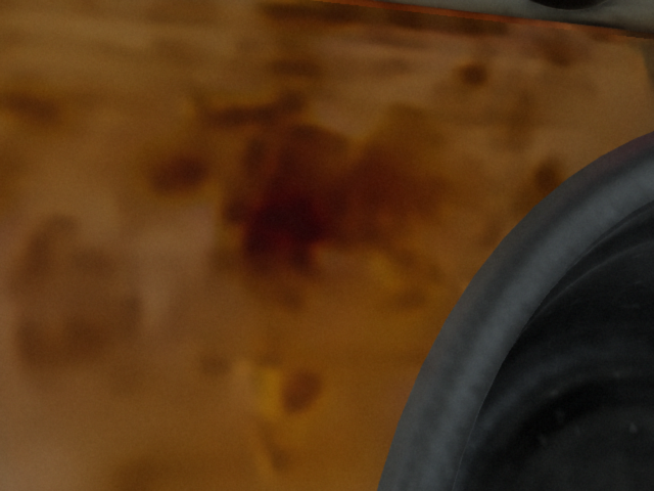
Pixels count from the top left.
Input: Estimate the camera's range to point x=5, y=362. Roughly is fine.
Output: Around 6 in.
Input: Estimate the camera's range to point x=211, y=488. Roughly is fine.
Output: Around 6 in.
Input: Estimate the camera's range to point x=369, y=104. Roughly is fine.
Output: Around 7 in.
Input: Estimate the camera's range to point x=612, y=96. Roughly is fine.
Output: Around 8 in.
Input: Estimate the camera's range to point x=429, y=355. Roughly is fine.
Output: Around 4 in.
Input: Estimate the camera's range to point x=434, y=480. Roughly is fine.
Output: Around 3 in.
